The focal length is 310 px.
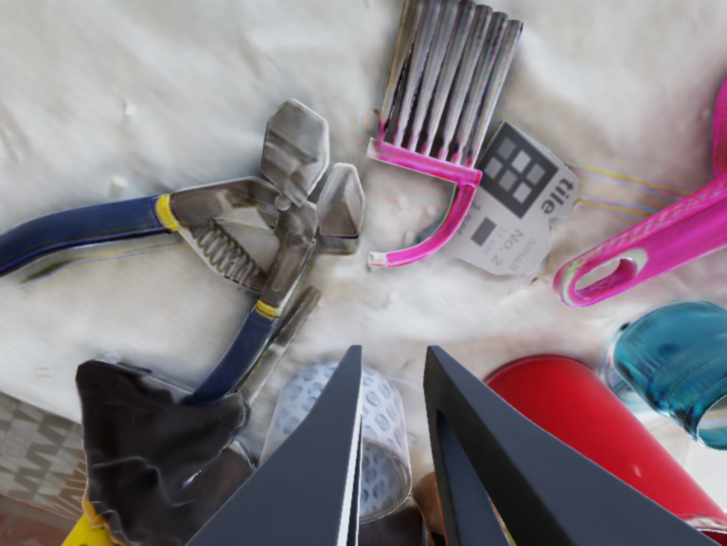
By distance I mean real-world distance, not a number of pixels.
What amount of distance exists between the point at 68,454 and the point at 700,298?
1.467 feet

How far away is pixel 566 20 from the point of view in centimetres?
12.2

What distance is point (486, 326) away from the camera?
0.184 meters

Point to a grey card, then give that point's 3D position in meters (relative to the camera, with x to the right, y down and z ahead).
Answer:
(520, 226), at (0.077, -0.023, 0.153)

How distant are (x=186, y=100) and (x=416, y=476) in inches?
11.61

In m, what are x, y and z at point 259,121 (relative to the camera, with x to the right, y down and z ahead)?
(-0.046, -0.067, 0.137)

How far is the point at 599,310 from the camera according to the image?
7.09 inches

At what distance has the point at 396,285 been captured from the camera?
174mm

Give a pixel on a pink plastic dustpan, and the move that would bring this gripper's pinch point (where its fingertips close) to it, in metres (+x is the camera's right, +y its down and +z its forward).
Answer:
(664, 240), offset (0.116, -0.038, 0.044)

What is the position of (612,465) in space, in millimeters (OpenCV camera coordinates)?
(108, 83, 134)

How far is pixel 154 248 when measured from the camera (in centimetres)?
16.3

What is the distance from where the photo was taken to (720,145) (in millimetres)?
134

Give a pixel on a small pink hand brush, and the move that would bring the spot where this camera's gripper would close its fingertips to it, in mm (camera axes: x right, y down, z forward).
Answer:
(493, 47), offset (40, -107, 31)

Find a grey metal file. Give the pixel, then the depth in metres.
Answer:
(268, 359), 0.190 metres

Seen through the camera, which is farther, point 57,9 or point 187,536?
point 187,536

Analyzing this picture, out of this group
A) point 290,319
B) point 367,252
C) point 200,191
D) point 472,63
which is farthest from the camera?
point 290,319

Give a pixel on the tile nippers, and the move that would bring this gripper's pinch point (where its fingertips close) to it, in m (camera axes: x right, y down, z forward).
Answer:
(267,243), offset (-0.054, -0.038, 0.066)

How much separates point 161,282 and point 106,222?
42mm

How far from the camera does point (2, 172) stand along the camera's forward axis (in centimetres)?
14.7

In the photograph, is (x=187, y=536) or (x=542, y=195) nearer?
(x=542, y=195)

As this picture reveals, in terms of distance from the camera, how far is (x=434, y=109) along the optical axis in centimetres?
12.5

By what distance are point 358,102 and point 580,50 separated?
0.093 m
